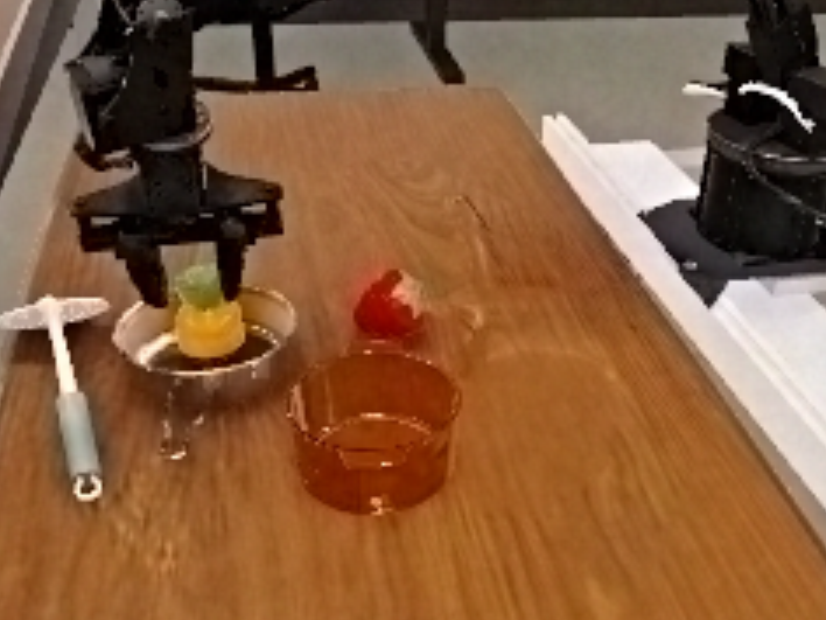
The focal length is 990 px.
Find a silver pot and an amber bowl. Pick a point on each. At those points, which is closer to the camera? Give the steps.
Silver pot: pixel (187, 390), depth: about 51.2 cm
Amber bowl: pixel (400, 457), depth: about 43.8 cm
Depths: 43.8 < 51.2
Closer: amber bowl
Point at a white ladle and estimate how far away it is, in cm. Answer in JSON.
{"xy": [82, 450], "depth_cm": 47.1}
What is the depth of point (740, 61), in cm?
66.1
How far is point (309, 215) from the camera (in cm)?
73.0
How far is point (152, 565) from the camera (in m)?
0.430
